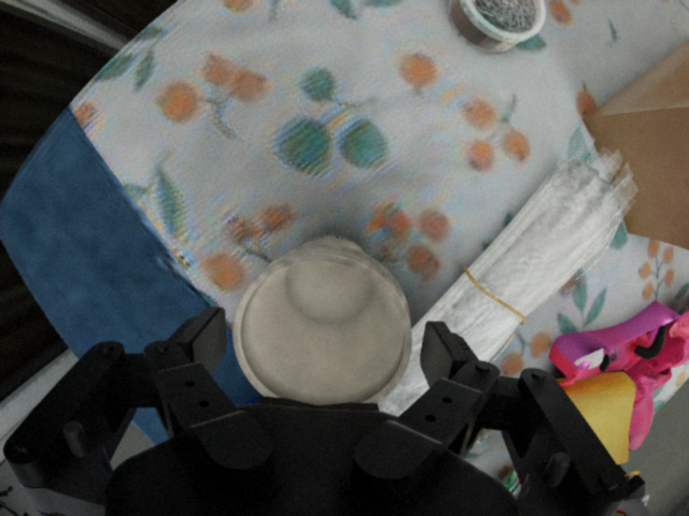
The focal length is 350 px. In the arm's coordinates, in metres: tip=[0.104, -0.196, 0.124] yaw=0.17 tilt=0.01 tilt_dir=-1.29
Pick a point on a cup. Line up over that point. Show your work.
Cup: at (299, 317)
Where the gripper would land: (328, 284)
Gap right in the image ≈ -0.016 m
Gap up in the image ≈ -0.022 m
Image right, in the arm's axes = (cos(yaw), sin(yaw)) = (cos(0.17), sin(0.17)) = (0.986, 0.169)
Image up, in the arm's axes = (-sin(yaw), cos(yaw)) = (-0.169, 0.986)
Move = gap right · image right + gap up · image up = -0.016 · (0.986, 0.169) + (-0.022) · (-0.169, 0.986) = (-0.012, -0.024) m
Goal = tip + move = (0.104, -0.196) + (-0.012, -0.024) = (0.092, -0.220) m
Length of the move = √((-0.012)² + (-0.024)²) = 0.027 m
Already lined up (within 0.02 m)? 0.027 ≥ 0.02, so no
